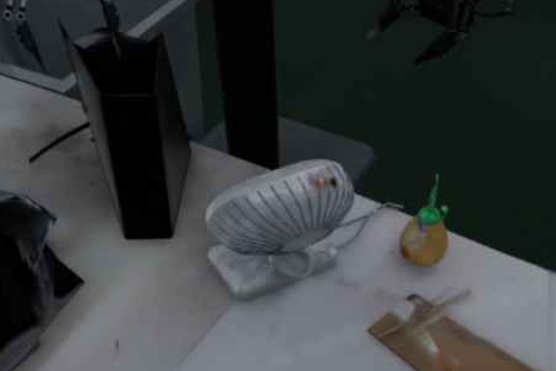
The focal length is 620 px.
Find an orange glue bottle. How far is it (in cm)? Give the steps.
Location: (414, 244)
Edge pixels: (399, 238), (448, 247)
Apparent size = √((448 − 399)² + (247 − 238)²) = 50 px
Physical size ≈ 6.2 cm
Depth = focal length × physical size ÷ apparent size = 620 × 6.2 ÷ 50 = 76.9 cm
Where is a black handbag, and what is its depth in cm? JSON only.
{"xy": [148, 152], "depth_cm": 74.5}
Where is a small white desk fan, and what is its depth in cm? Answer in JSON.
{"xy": [255, 213], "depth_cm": 63.0}
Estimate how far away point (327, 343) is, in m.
0.731
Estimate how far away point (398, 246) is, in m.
0.834
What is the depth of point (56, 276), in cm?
75.2
